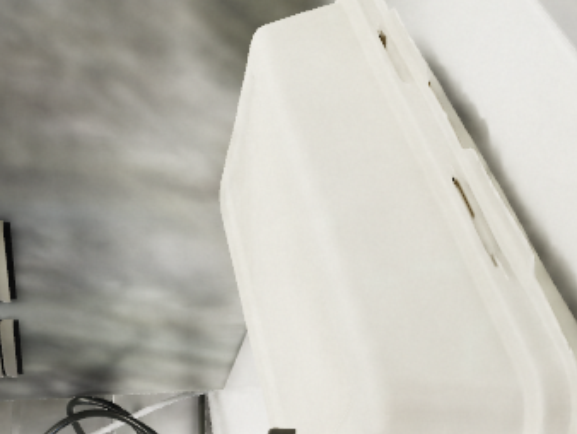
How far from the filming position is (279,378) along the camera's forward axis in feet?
0.84

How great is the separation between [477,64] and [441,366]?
15.2 centimetres

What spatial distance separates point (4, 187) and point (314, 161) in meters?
0.27

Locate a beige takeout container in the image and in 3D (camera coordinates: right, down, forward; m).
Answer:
(379, 354), at (0.026, 0.039, 0.168)

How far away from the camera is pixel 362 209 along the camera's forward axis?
0.20 metres

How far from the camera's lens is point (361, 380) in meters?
0.17

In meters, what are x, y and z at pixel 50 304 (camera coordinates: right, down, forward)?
(-0.188, 0.072, 0.499)

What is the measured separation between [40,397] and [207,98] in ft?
1.24

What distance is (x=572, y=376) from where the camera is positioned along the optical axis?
153 millimetres

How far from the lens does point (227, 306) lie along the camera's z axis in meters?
0.55

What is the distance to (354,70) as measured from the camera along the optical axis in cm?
24.6

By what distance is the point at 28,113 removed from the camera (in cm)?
37.1

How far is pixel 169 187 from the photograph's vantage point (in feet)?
1.41

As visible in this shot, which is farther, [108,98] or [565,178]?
[108,98]

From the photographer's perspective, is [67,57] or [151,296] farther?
[151,296]

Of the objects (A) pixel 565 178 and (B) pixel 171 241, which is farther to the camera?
(B) pixel 171 241

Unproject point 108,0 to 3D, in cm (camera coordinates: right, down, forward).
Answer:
(-9.0, -10.8, 33.3)

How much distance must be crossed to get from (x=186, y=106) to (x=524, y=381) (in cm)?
28.2
